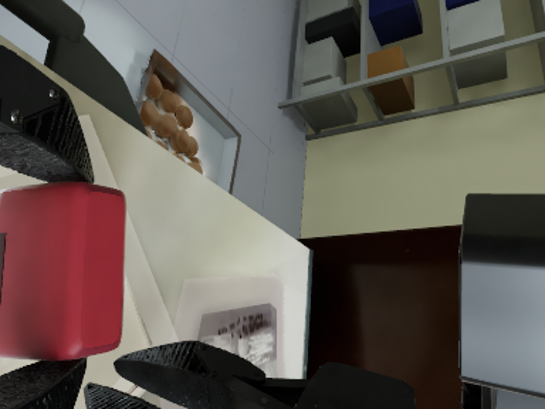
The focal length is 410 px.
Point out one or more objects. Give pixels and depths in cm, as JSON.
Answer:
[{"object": "brown oval food", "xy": [146, 117], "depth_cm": 141.8}, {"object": "red self-inking stamp", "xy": [68, 286], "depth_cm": 14.2}]

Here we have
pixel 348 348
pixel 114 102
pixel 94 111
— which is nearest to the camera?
pixel 94 111

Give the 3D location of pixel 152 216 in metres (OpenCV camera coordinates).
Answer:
(-0.092, 0.009, 0.304)

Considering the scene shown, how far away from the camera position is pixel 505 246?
0.102 m

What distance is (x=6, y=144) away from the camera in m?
0.125

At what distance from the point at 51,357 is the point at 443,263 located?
487mm

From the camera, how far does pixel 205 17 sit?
1908 mm

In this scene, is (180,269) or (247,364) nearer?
(247,364)

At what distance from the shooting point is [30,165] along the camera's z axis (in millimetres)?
147

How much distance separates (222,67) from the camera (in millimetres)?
1992

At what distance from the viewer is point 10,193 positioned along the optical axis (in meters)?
0.165

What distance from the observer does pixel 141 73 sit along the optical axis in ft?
4.933

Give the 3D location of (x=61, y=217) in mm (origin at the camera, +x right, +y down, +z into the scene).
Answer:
(-79, 5, 148)

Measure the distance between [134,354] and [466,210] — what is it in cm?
21.1

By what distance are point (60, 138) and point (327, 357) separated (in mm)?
494

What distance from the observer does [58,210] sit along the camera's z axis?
0.149 meters

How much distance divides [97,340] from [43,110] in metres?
0.084

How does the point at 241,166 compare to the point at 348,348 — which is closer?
the point at 348,348
